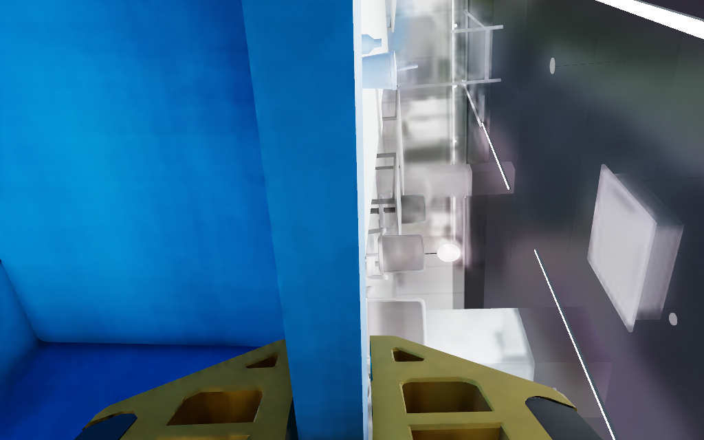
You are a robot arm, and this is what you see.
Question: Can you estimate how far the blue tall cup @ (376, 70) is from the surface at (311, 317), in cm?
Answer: They're about 118.1 cm apart.

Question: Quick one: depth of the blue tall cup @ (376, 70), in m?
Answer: Roughly 1.162 m from the viewpoint.

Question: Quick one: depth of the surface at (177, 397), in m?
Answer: Estimated at 0.068 m.

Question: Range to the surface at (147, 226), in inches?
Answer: That's 8.0 in.

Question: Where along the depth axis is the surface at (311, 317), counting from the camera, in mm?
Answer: Looks like 38 mm.

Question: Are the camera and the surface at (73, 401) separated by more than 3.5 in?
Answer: yes

